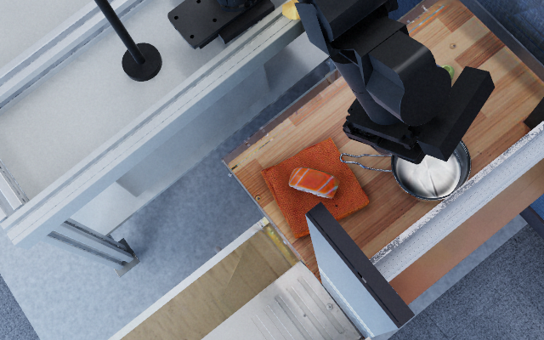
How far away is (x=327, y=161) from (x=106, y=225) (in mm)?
581

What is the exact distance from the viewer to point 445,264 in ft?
2.496

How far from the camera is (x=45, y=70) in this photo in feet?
3.061

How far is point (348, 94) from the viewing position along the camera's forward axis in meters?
0.838

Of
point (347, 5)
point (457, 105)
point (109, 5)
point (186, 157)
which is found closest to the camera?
point (347, 5)

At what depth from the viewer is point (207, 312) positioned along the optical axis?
892mm

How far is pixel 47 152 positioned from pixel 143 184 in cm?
29.7

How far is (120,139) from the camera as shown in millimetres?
860

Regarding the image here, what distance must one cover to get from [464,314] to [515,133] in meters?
0.598

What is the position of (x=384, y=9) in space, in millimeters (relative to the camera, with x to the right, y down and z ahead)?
(103, -147, 560)

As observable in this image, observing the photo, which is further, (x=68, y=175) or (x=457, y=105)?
(x=68, y=175)

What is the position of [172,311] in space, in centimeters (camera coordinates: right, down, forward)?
(-14.7, 20.8, 89.8)

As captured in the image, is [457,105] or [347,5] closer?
[347,5]

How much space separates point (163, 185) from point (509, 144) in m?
0.680

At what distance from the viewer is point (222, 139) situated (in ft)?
4.054

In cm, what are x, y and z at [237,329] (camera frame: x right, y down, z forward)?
(-4.3, 19.9, 76.2)

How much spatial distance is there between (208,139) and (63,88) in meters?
0.360

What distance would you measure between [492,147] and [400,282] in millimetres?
216

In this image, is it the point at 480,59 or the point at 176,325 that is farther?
the point at 176,325

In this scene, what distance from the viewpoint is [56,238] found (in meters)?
0.979

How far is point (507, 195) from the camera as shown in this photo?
77.8cm

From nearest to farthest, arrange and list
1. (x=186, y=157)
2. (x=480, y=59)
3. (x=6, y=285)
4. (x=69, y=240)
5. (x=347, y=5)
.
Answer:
(x=347, y=5) < (x=480, y=59) < (x=69, y=240) < (x=186, y=157) < (x=6, y=285)

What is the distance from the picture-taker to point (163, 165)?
1183 mm
